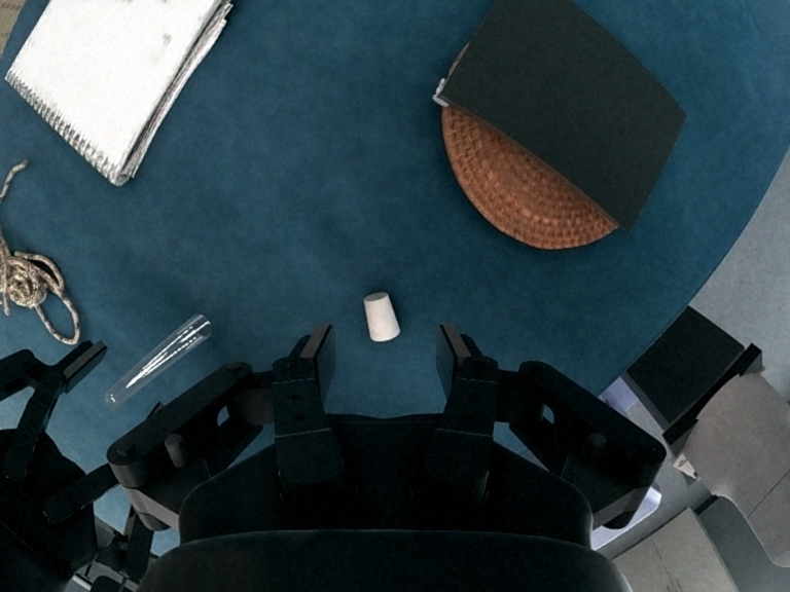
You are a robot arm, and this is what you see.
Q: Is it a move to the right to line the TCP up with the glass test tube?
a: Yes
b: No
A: b
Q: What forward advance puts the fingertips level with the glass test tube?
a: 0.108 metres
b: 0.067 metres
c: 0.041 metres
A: b
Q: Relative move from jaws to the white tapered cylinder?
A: Left 0.003 metres; up 0.002 metres; forward 0.064 metres.
